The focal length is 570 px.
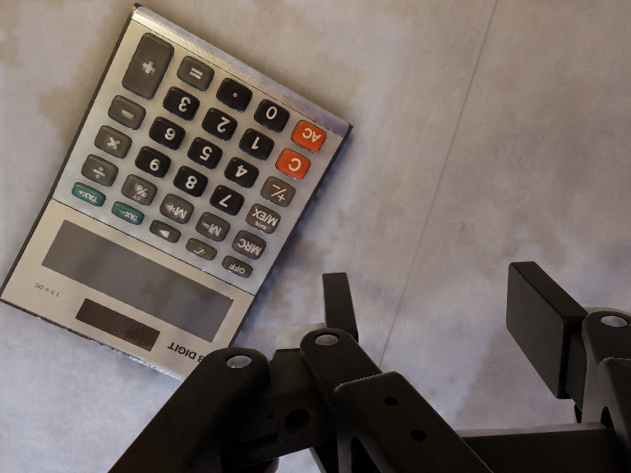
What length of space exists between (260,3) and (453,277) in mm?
156

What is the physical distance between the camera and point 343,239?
0.898ft

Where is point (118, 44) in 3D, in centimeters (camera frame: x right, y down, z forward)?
(-7.9, -7.7, 22.9)

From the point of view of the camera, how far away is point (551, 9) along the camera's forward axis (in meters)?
0.244

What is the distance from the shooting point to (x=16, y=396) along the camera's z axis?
0.293 m

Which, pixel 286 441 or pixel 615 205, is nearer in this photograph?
pixel 286 441

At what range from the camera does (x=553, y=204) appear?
0.273m

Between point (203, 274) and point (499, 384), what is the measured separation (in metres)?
0.169

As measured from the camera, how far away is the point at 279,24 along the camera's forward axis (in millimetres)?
241

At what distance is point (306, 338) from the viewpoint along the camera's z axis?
0.389ft

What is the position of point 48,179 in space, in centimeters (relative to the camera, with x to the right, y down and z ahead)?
(-12.1, -2.6, 25.8)

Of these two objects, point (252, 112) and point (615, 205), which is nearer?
point (252, 112)

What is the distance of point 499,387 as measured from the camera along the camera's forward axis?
30.5cm

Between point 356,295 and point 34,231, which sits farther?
point 356,295

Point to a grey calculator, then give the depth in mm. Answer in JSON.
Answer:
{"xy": [204, 239], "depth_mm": 254}

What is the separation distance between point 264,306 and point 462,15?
0.532 ft

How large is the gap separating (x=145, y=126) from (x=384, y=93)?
10.4 centimetres

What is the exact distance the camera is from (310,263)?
277mm
